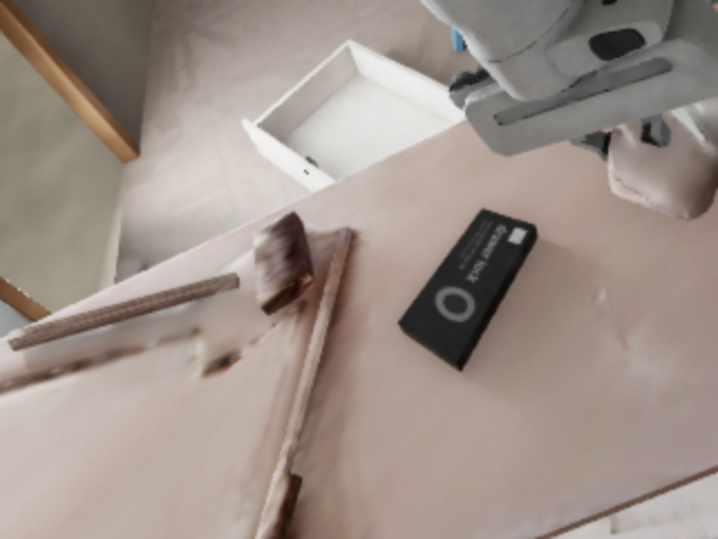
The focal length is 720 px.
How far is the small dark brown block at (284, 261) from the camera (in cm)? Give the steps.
Real span: about 5.9 cm
Opposite edges: (255, 268), (310, 256)
Span in the image = sqrt((310 - 255)^2 + (268 - 256)^2) = 56 px
Distance from the camera = focal length * real span / span in the image = 720 * 5.9 / 56 = 75.9 cm
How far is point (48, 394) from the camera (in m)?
0.789
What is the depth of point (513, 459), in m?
0.562
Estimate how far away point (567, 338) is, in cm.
59.7
